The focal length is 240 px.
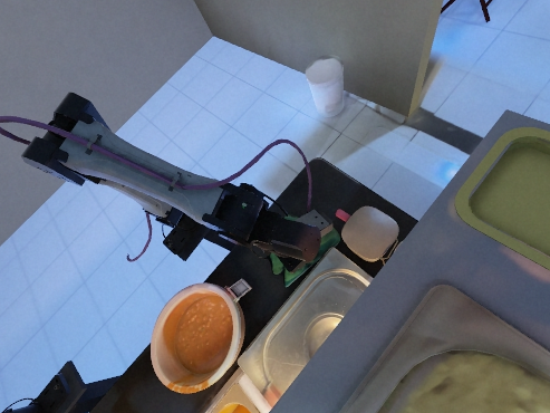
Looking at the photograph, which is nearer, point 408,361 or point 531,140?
point 408,361

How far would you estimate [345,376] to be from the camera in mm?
148

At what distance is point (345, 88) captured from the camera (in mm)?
1810

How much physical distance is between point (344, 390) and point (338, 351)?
2.2 centimetres

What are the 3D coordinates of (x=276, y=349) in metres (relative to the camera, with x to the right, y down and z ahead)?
(0.006, 0.322, 0.526)

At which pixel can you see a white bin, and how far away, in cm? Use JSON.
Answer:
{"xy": [321, 77], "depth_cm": 151.4}

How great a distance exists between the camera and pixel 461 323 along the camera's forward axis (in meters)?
0.133

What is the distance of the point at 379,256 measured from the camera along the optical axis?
1.603ft

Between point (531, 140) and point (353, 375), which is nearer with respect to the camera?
point (353, 375)

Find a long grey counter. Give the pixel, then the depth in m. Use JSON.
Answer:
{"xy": [373, 324], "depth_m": 0.154}

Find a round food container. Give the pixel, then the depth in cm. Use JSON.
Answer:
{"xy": [205, 343], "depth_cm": 58.2}

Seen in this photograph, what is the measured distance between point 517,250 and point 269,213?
0.968 feet

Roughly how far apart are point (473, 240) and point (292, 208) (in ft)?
1.731

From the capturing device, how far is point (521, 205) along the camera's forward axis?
15.9cm

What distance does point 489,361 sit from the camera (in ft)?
0.425

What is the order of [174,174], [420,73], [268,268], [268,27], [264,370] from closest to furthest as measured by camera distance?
1. [174,174]
2. [264,370]
3. [268,268]
4. [420,73]
5. [268,27]

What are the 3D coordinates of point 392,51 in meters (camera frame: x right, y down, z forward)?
(0.640, -0.821, 1.310)

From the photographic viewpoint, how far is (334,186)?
65.7 cm

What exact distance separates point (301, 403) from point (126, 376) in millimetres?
703

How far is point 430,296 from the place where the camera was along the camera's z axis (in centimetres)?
14.4
